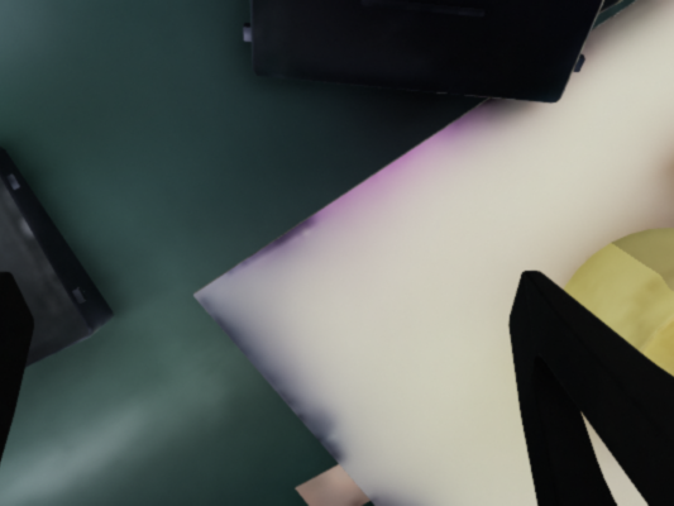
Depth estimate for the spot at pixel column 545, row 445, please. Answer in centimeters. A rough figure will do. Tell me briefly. 10 cm from the camera.
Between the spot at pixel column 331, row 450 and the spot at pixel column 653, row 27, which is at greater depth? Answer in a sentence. I think the spot at pixel column 331, row 450.
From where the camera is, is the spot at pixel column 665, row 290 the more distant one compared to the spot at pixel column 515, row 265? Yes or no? no
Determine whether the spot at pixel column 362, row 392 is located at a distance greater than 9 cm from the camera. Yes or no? yes
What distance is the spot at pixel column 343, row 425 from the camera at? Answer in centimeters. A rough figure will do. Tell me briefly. About 20 cm.
